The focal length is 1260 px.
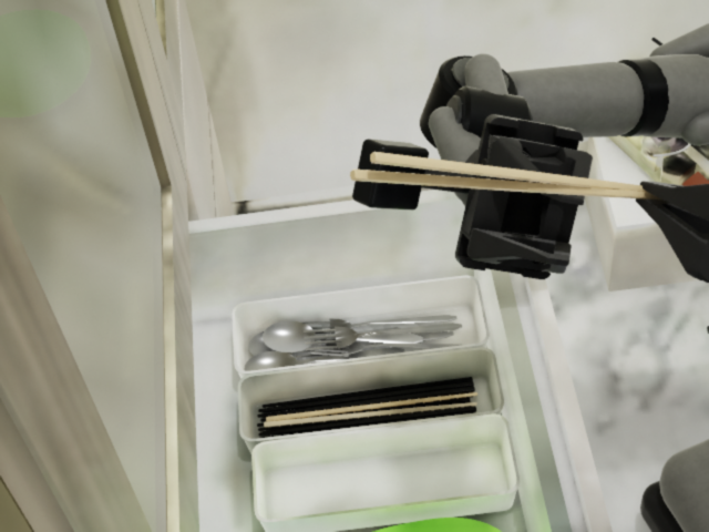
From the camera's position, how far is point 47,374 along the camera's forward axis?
61.7cm

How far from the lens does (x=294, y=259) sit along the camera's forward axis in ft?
4.56

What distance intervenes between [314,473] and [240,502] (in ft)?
0.27

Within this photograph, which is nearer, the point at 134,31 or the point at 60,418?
the point at 60,418

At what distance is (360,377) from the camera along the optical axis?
1.36 m

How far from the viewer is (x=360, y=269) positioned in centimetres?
141.4

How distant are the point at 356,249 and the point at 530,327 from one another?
0.24 metres

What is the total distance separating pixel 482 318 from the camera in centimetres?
137.7

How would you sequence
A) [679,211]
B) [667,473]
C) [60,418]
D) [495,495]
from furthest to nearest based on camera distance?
[667,473] > [495,495] > [679,211] > [60,418]

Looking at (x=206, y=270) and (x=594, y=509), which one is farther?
(x=206, y=270)

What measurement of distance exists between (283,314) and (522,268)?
2.011 ft

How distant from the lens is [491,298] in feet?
4.28

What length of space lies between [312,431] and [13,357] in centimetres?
79.8

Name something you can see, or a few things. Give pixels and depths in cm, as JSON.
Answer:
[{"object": "black chopsticks", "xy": [346, 423], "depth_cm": 134.4}, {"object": "white tray", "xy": [305, 500], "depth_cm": 130.0}]

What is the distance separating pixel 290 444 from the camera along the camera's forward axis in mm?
1296

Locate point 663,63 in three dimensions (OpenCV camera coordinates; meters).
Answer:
(0.254, -0.167, 1.035)

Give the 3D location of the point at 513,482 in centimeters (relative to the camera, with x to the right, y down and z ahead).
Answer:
(16.0, 21.8, 126.3)

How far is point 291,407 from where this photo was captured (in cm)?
136.3
